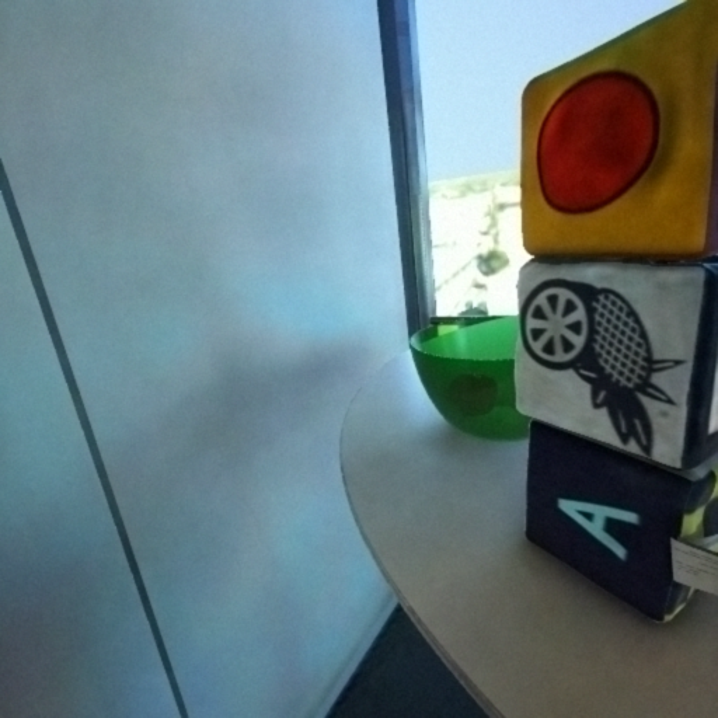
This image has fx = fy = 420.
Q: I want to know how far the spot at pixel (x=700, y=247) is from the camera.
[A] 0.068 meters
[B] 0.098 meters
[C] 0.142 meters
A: C
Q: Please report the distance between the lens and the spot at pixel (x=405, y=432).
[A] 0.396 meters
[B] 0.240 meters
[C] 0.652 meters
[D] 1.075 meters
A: A
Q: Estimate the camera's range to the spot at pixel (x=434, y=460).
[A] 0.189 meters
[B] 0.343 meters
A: B
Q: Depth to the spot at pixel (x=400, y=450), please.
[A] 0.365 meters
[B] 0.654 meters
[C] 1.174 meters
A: A
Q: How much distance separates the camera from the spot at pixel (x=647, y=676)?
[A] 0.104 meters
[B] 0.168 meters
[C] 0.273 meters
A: B
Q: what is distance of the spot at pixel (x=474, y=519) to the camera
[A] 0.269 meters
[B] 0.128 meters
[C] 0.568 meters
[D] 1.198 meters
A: A
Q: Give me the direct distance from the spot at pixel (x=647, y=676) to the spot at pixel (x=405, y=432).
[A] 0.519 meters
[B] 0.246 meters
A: B
